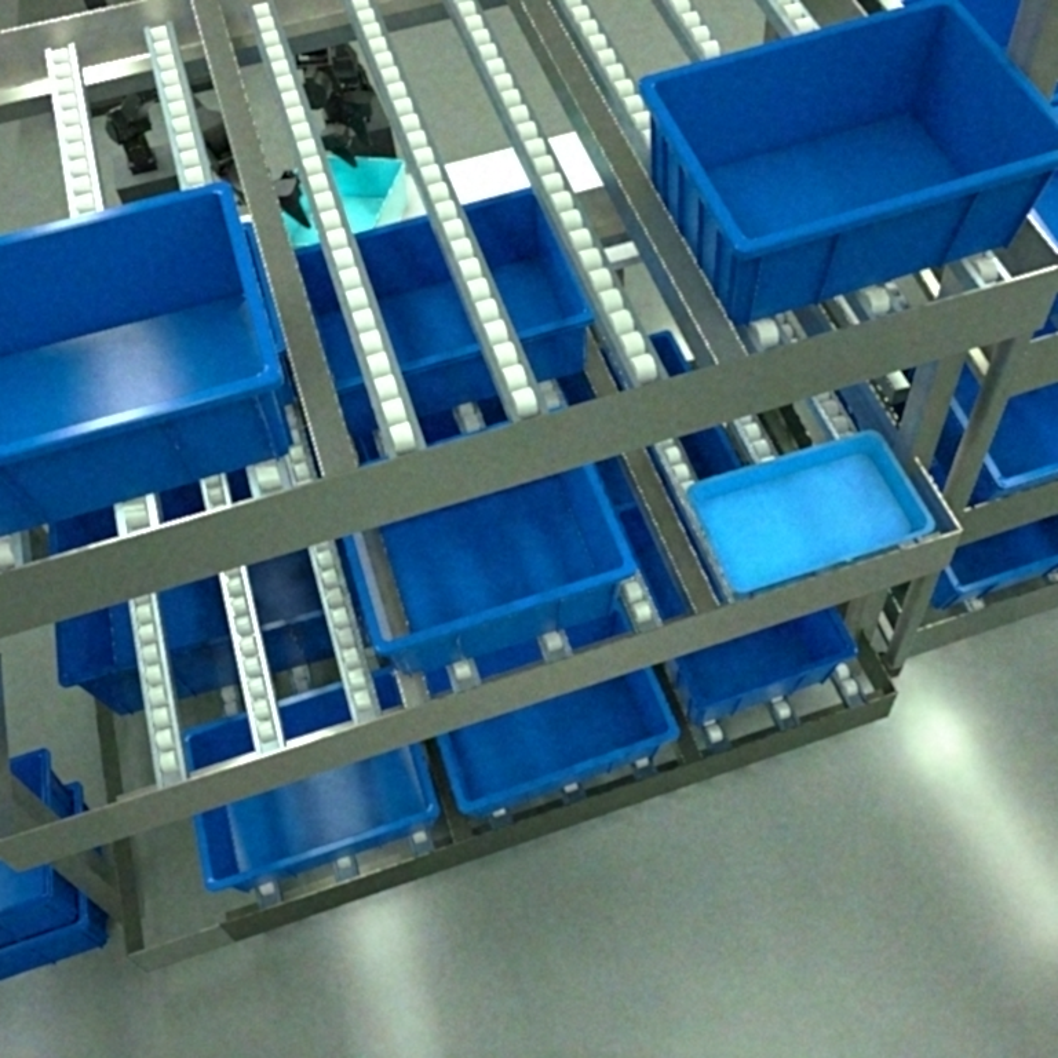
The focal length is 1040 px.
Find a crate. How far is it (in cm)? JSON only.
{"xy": [832, 120], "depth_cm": 130.9}
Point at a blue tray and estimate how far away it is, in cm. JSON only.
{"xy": [816, 529], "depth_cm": 161.2}
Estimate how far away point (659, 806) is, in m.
2.059
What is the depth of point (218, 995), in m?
1.904
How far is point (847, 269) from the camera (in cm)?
115.8
